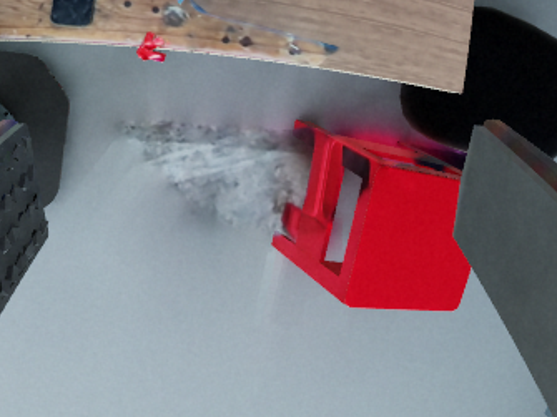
how far away is the spot at pixel column 537, row 299 from the red plastic stool at column 396, row 241
Measure in meters.
Answer:
0.944
Say whether the spot at pixel column 468, row 100 sits closer to the lens than the spot at pixel column 388, row 60 does.
Answer:
no
In this picture, how far from the camera is the red plastic stool at column 396, row 241, in meters?
Answer:
0.987
Length of the straight line joining the spot at pixel column 413, row 233 and the spot at pixel column 44, row 135, in meters?
Answer:
0.889
How far does the spot at pixel column 388, row 60 sit from the spot at pixel column 544, row 163, in meters?
Answer:
0.572
Distance between the spot at pixel column 320, row 44 and the spot at pixel column 468, row 100 please
Measure in meters.
Answer:
0.667
